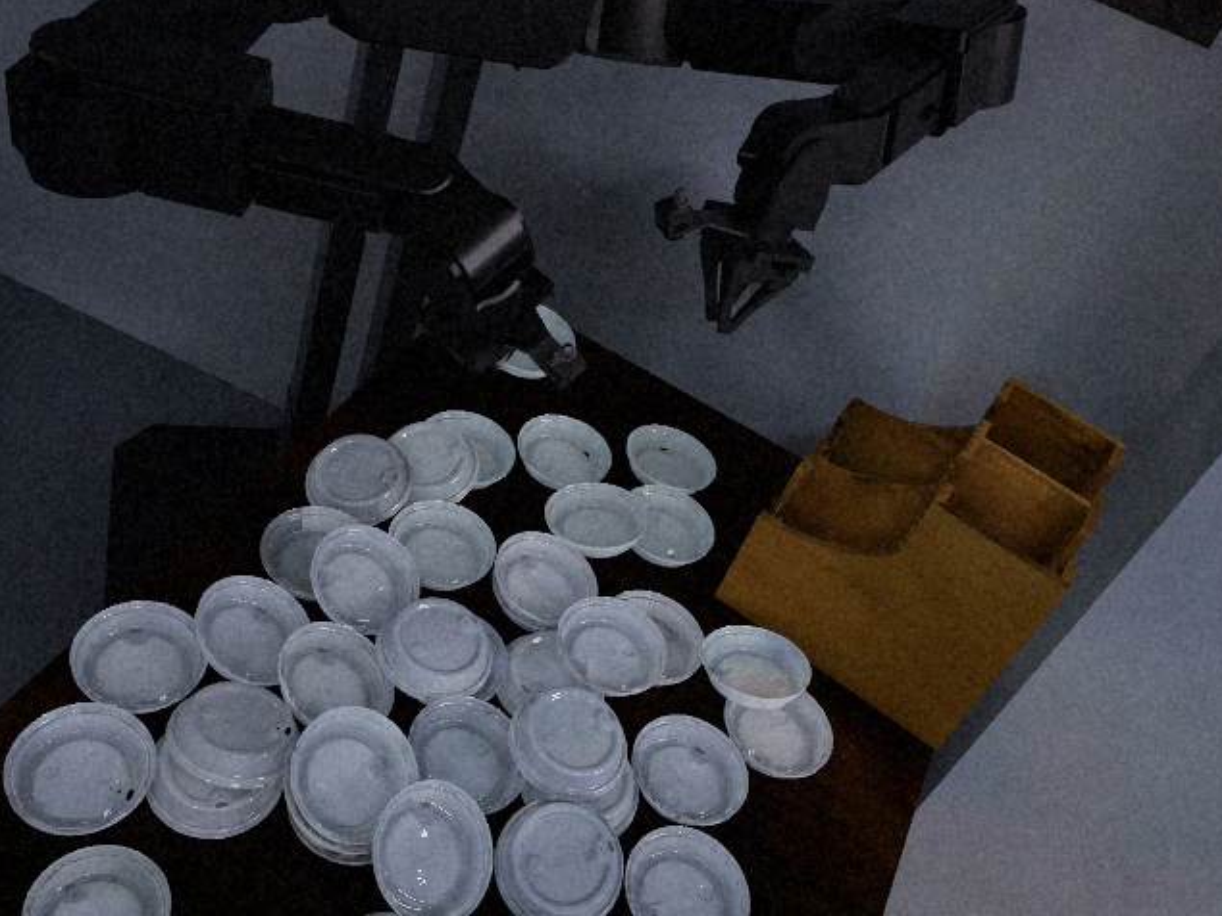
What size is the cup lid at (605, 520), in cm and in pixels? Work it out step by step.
Physical size: about 9.0 cm
Opposite edges: (546, 520), (648, 520)
Apparent size = 648 - 546 = 102 px
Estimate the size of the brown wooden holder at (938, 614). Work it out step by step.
Physical size: about 31.1 cm
Opposite edges: (828, 675), (1029, 387)
Apparent size = sqrt((1029 - 828)^2 + (675 - 387)^2) = 351 px
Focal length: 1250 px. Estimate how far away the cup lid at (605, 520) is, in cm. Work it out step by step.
Depth = focal length * physical size / apparent size = 1250 * 9.0 / 102 = 110.3 cm
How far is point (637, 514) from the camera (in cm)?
109.8
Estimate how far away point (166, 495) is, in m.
2.054
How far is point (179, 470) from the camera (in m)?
2.102
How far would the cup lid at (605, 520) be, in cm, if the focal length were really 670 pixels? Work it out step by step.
Depth = focal length * physical size / apparent size = 670 * 9.0 / 102 = 59.1 cm
